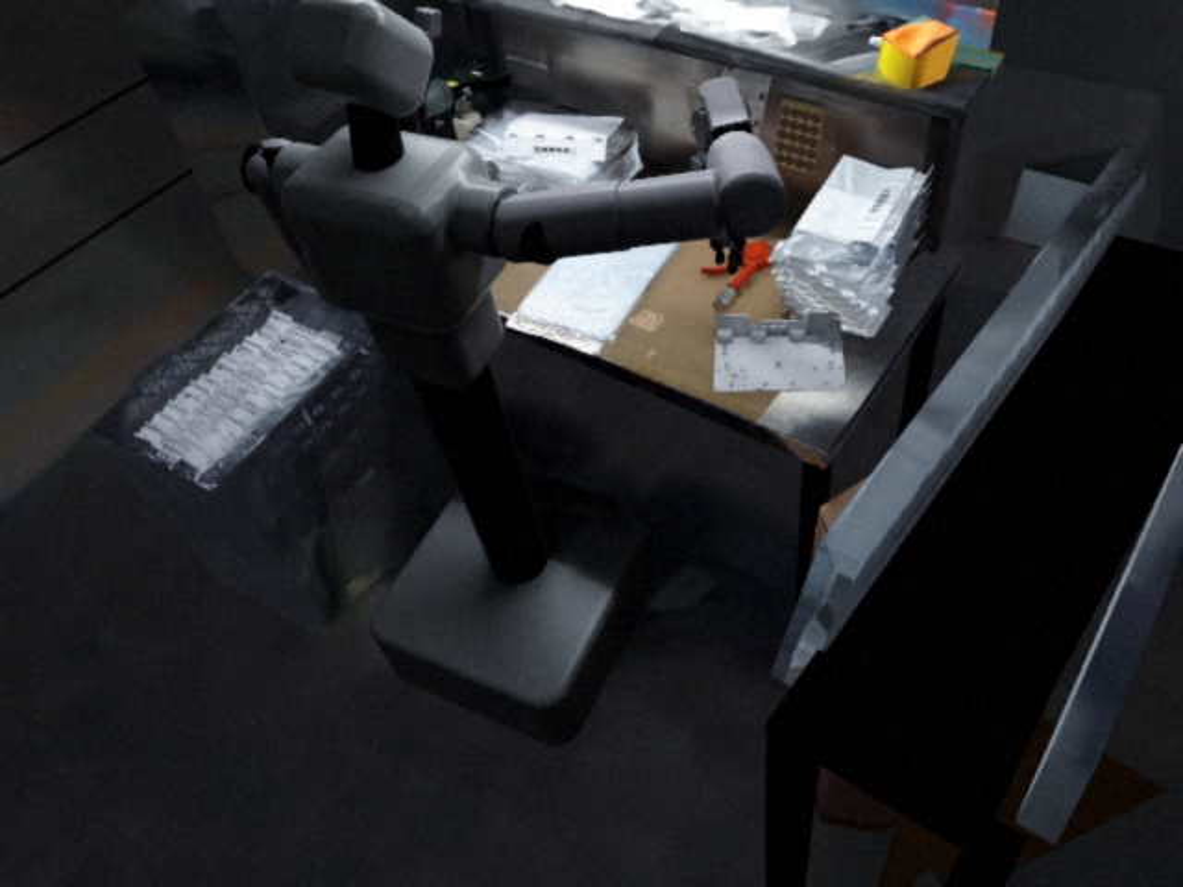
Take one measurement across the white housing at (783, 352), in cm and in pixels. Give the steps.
Physical size ~ 21.8 cm
Opposite edges: (715, 352), (842, 352)
Size in the image = 842 - 715 = 127 px
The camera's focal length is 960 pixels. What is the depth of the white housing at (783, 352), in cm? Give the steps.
Depth = focal length * physical size / size in the image = 960 * 21.8 / 127 = 164.8 cm
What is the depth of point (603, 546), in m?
2.069
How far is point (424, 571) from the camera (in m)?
2.091
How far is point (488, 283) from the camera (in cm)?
141.0
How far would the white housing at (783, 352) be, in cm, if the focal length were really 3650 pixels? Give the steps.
Depth = focal length * physical size / size in the image = 3650 * 21.8 / 127 = 626.5 cm
